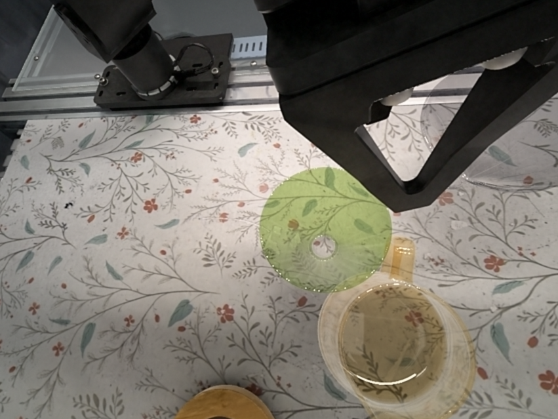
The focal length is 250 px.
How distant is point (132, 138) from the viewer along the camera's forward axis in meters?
0.355

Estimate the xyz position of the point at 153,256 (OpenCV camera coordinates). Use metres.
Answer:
(-0.145, 0.056, 0.287)

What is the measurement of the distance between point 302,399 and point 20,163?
491 millimetres

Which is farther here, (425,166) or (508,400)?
(508,400)

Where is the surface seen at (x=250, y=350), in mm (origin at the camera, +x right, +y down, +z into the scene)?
(-28, 138, 235)

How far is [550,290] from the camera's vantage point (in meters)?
0.211

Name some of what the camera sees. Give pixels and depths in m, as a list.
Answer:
- wooden ring (235, 412): 0.195 m
- yellow glass coffee pot (393, 332): 0.217 m
- green dripper (357, 243): 0.208 m

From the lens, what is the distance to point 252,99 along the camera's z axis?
34.6 centimetres

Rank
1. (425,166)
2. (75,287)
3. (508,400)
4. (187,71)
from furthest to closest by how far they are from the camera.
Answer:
(187,71)
(75,287)
(508,400)
(425,166)

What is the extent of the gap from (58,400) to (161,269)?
164mm

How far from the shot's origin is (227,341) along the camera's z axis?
0.792ft

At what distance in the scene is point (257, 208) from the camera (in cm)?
28.6

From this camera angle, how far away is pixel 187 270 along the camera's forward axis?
27.5 cm

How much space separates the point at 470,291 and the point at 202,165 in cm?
31.3

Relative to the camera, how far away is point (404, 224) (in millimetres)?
252

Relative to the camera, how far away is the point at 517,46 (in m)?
0.046

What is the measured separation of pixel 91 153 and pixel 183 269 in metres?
0.228

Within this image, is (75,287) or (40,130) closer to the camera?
(75,287)
